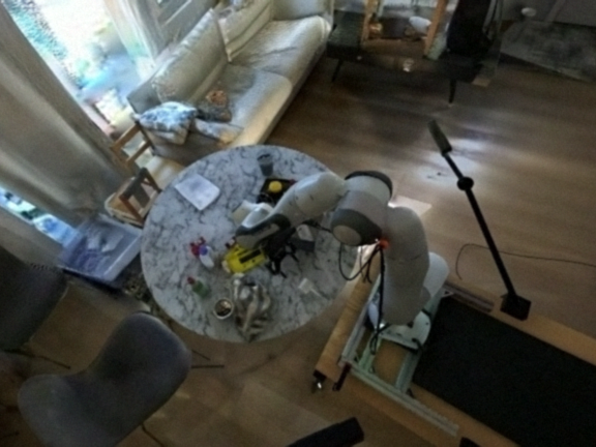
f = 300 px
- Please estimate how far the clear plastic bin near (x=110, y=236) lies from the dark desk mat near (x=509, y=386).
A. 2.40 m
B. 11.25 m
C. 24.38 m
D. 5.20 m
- A
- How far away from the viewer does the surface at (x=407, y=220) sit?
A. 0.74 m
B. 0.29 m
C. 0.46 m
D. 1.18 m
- A
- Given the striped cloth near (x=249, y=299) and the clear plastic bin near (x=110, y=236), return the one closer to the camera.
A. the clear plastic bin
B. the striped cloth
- B
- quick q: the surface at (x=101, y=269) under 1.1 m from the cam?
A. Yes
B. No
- B
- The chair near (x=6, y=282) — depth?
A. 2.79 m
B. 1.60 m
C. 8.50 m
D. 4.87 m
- B
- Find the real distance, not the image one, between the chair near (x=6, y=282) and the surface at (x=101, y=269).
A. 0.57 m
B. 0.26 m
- A
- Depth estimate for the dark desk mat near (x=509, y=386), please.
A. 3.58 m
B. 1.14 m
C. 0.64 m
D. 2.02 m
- B
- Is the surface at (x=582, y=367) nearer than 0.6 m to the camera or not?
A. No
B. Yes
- A
